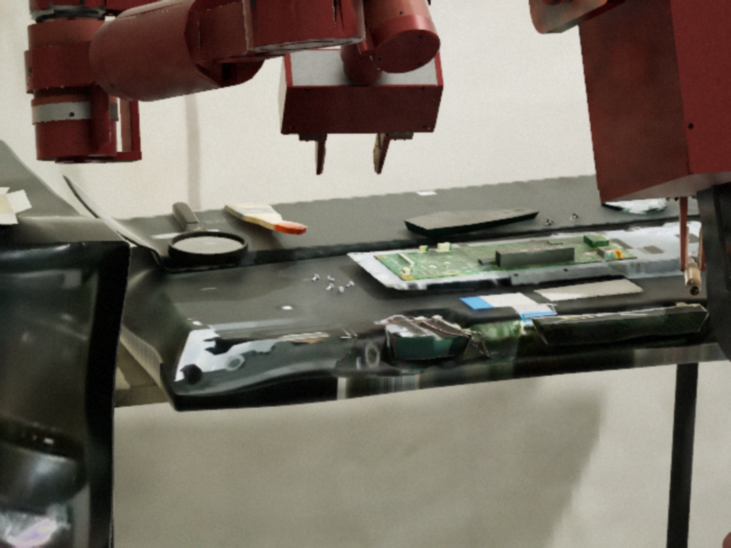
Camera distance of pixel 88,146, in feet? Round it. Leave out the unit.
7
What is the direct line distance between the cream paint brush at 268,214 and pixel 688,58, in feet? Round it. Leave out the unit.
3
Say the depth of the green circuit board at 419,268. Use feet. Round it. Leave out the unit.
8
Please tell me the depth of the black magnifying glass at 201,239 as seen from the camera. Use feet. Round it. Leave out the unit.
9
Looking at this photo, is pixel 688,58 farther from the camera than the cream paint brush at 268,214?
No.
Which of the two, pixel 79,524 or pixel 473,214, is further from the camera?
pixel 473,214
